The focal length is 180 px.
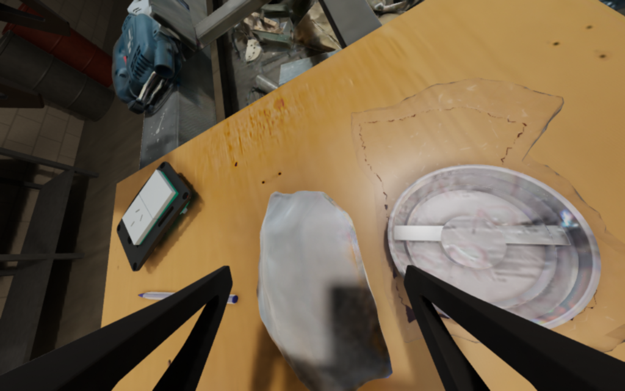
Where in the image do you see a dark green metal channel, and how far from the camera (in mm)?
(262, 35), 709 mm

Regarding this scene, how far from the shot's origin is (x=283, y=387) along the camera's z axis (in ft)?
0.48

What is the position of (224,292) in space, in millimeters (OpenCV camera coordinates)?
(-47, 51, 97)

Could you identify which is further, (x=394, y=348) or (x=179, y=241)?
(x=179, y=241)

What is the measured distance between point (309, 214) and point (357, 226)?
86mm

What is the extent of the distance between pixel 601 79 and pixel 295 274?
248 millimetres

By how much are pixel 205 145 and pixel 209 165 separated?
0.118 feet

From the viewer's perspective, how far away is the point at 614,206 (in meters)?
0.11

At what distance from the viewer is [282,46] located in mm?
718

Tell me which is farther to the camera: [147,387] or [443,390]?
[147,387]

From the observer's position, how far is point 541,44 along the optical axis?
14.9 centimetres

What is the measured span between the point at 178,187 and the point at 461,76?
31.1cm

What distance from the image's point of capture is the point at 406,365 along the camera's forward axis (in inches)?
4.92

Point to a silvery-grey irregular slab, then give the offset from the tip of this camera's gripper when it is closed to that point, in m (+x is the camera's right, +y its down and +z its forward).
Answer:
[336, 334], offset (0.007, 0.014, -0.027)

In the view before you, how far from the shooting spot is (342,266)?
0.268 ft

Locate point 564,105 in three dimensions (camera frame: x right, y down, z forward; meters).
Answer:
(0.184, -0.066, 0.133)

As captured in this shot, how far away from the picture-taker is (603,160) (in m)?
0.12

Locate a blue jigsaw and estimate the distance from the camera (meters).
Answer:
(163, 31), 0.346 meters

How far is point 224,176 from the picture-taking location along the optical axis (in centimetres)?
23.0

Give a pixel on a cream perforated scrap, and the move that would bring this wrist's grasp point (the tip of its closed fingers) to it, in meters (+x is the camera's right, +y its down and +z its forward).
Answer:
(252, 54), offset (-0.257, -0.643, 0.668)

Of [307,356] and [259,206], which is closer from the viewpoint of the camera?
[307,356]
